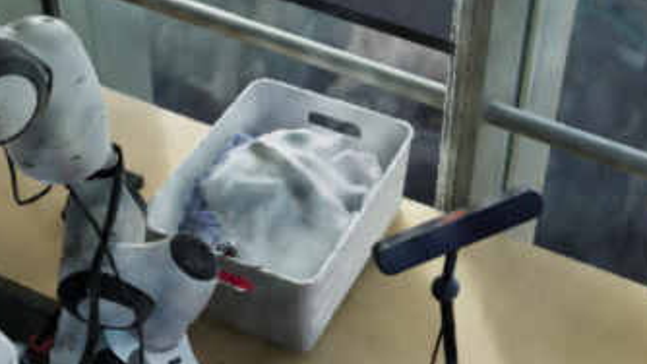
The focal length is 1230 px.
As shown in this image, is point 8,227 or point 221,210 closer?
point 221,210

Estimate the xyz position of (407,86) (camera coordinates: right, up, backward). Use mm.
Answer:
(137, 156, -1991)

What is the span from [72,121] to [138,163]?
884mm

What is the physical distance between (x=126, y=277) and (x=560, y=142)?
784 mm

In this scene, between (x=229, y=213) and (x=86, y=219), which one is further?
(x=229, y=213)

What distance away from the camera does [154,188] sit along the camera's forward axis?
206.8 cm

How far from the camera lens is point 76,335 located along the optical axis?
1515mm

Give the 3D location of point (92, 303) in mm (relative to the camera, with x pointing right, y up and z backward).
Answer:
(-258, -135, -1392)

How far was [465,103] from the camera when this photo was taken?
191.9 cm

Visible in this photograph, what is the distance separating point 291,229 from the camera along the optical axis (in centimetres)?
182.4

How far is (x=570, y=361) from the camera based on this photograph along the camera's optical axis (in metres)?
1.811

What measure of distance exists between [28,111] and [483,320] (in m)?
0.947

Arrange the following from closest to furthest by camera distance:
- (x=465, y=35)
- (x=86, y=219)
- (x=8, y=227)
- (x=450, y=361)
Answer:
(x=450, y=361) < (x=86, y=219) < (x=465, y=35) < (x=8, y=227)

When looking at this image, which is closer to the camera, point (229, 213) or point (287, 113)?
point (229, 213)

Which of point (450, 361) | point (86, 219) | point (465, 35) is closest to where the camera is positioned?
point (450, 361)

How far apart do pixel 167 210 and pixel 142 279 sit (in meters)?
0.446

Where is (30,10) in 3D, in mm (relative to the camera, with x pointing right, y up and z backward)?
(-597, 349, -2513)

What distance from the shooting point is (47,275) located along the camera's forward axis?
1.922 metres

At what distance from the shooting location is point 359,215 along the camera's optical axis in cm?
179.6

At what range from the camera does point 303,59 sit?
206.4cm

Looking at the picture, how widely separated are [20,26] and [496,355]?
918mm

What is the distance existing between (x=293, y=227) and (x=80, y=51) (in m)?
0.663

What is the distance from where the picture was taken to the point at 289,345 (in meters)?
1.817
